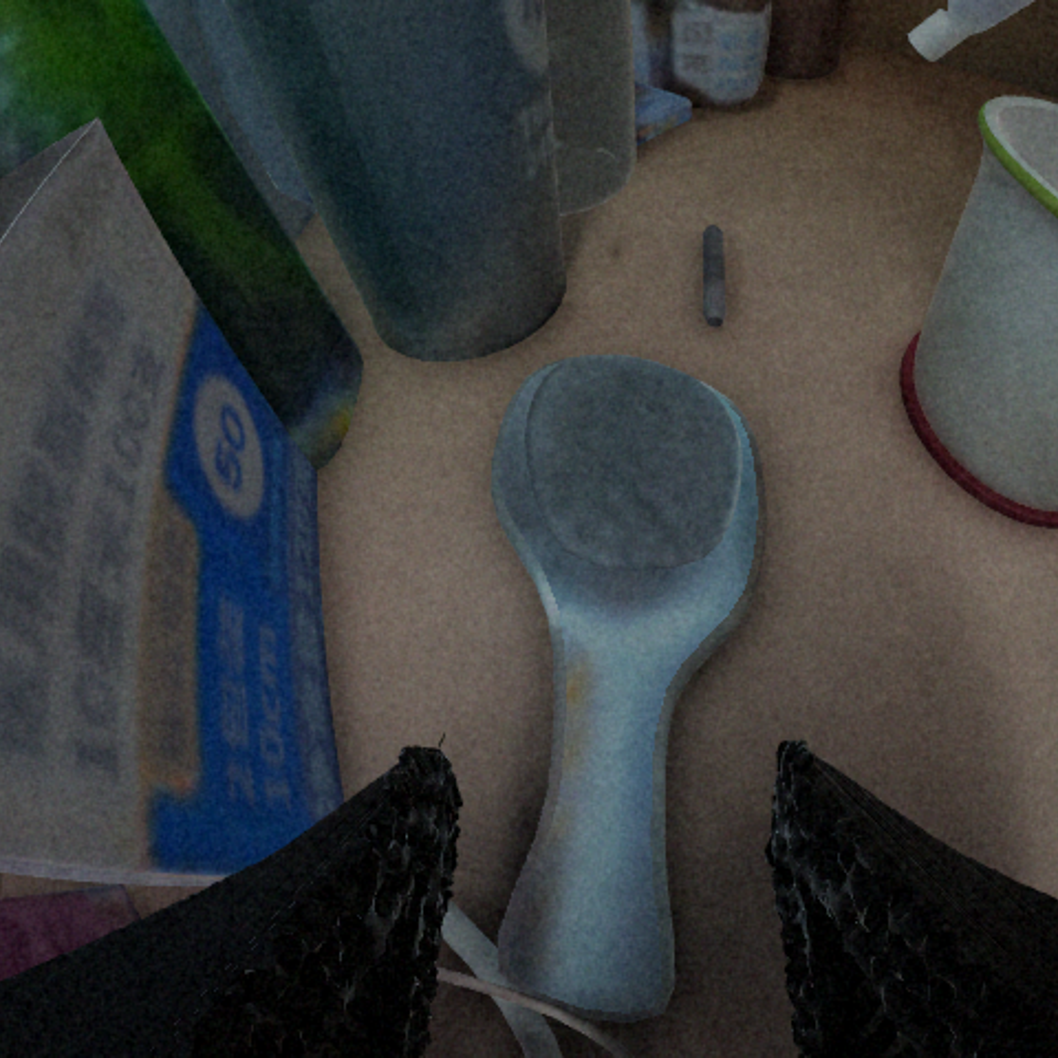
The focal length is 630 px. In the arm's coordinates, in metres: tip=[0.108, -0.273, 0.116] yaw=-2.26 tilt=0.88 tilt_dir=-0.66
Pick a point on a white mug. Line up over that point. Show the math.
White mug: pixel (1050, 311)
Spot straight below the gripper: (617, 802)
Offset right in the image ≈ 0.099 m
Offset up in the image ≈ 0.087 m
Image right, in the arm's axes = (cos(yaw), sin(yaw)) = (cos(-2.26), sin(-2.26)) = (-0.636, -0.772)
Image up, in the arm's axes = (-sin(yaw), cos(yaw)) = (0.772, -0.636)
Move = offset right × image right + offset up × image up = 0.099 × (-0.636, -0.772) + 0.087 × (0.772, -0.636) = (0.004, -0.132) m
Target = tip + move = (0.108, -0.273) + (0.004, -0.132) = (0.112, -0.405) m
Length of the move = √(0.004² + (-0.132)²) = 0.132 m
Already lined up (within 0.02 m)? 0.132 ≥ 0.02, so no
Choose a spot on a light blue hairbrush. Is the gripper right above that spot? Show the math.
Light blue hairbrush: pixel (594, 505)
Spot straight below the gripper: (617, 802)
Offset right in the image ≈ -0.005 m
Offset up in the image ≈ 0.067 m
Image right, in the arm's axes = (cos(yaw), sin(yaw)) = (cos(-2.26), sin(-2.26)) = (-0.636, -0.772)
Image up, in the arm's axes = (-sin(yaw), cos(yaw)) = (0.772, -0.636)
Move = offset right × image right + offset up × image up = -0.005 × (-0.636, -0.772) + 0.067 × (0.772, -0.636) = (0.055, -0.039) m
Target = tip + move = (0.108, -0.273) + (0.055, -0.039) = (0.163, -0.312) m
Length of the move = √(0.055² + (-0.039)²) = 0.067 m
Lined up (within 0.02 m)? 0.067 ≥ 0.02, so no
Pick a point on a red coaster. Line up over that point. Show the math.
Red coaster: pixel (990, 494)
Spot straight below the gripper: (617, 802)
Offset right in the image ≈ 0.112 m
Offset up in the image ≈ 0.078 m
Image right, in the arm's axes = (cos(yaw), sin(yaw)) = (cos(-2.26), sin(-2.26)) = (-0.636, -0.772)
Image up, in the arm's axes = (-sin(yaw), cos(yaw)) = (0.772, -0.636)
Move = offset right × image right + offset up × image up = 0.112 × (-0.636, -0.772) + 0.078 × (0.772, -0.636) = (-0.011, -0.136) m
Target = tip + move = (0.108, -0.273) + (-0.011, -0.136) = (0.097, -0.409) m
Length of the move = √((-0.011)² + (-0.136)²) = 0.136 m
Already lined up (within 0.02 m)? 0.136 ≥ 0.02, so no
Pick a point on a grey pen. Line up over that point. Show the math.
Grey pen: pixel (710, 300)
Spot straight below the gripper: (617, 802)
Offset right in the image ≈ 0.032 m
Offset up in the image ≈ 0.153 m
Image right, in the arm's axes = (cos(yaw), sin(yaw)) = (cos(-2.26), sin(-2.26)) = (-0.636, -0.772)
Image up, in the arm's axes = (-sin(yaw), cos(yaw)) = (0.772, -0.636)
Move = offset right × image right + offset up × image up = 0.032 × (-0.636, -0.772) + 0.153 × (0.772, -0.636) = (0.098, -0.122) m
Target = tip + move = (0.108, -0.273) + (0.098, -0.122) = (0.206, -0.395) m
Length of the move = √(0.098² + (-0.122)²) = 0.156 m
Already lined up (within 0.02 m)? 0.156 ≥ 0.02, so no
